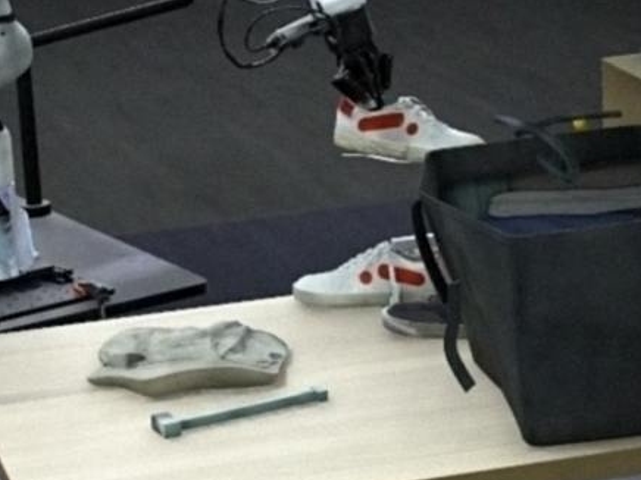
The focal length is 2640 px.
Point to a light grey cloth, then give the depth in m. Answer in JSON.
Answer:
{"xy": [205, 350], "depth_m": 3.632}

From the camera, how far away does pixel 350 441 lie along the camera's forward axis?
3.342 m

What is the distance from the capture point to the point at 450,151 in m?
3.537

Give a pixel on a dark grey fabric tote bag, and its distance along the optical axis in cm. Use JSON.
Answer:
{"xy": [588, 241], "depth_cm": 321.5}

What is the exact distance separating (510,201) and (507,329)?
0.802ft

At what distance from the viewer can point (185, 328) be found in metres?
3.713

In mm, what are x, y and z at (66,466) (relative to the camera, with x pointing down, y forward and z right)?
(284, 3307, -319)

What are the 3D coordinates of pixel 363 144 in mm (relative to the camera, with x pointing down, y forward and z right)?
(-143, 3970, 65)

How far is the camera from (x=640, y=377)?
10.739 feet

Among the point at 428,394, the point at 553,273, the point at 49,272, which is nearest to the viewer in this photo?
the point at 553,273

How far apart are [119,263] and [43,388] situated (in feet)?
2.188

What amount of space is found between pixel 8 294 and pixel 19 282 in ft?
0.201

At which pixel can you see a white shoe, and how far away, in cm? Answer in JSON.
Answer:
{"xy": [402, 132], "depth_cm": 394.7}

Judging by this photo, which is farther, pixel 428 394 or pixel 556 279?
pixel 428 394

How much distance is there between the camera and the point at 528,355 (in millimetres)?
3239

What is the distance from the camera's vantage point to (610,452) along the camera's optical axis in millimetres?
3259

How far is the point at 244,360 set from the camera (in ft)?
11.886

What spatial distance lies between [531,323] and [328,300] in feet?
2.308

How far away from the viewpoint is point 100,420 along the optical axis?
3466mm
